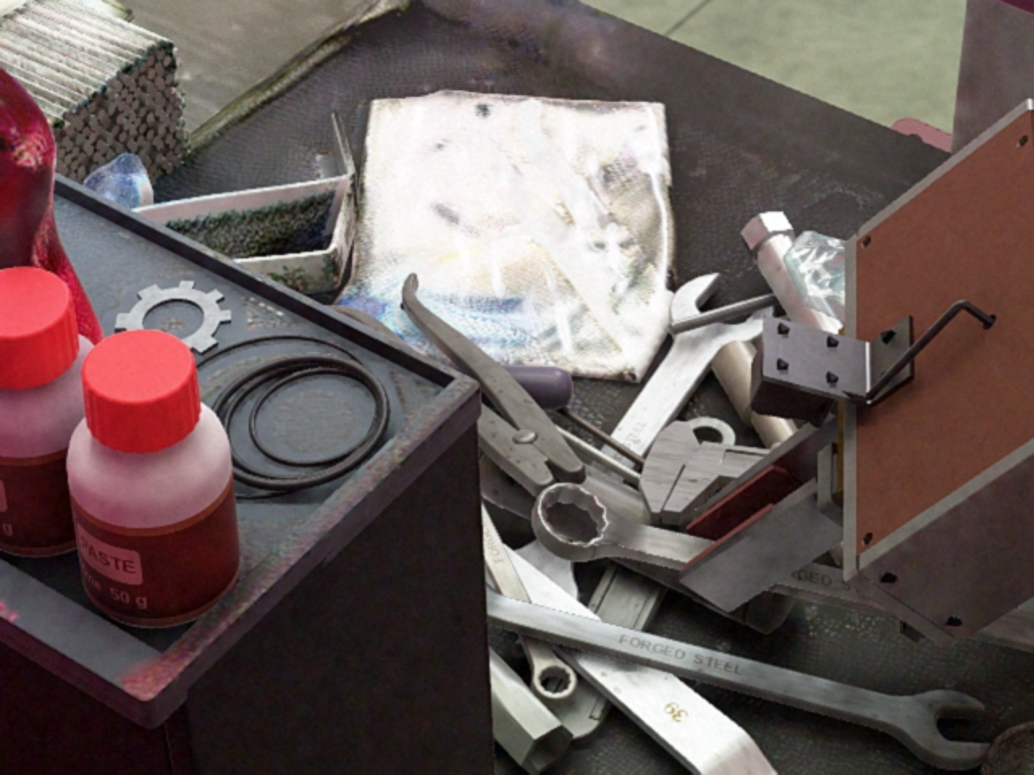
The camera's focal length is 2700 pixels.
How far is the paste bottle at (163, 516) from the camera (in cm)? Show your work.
Actual size ≈ 3.9 cm
Endpoints: (74, 528), (235, 508)
Size in pixels = √((235 − 74)² + (528 − 508)²) = 162 px
Distance = focal length × actual size / size in pixels = 2700 × 3.9 / 162 = 65.0 cm
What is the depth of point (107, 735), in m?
0.693
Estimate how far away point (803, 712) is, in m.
0.910
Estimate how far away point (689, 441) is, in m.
0.980
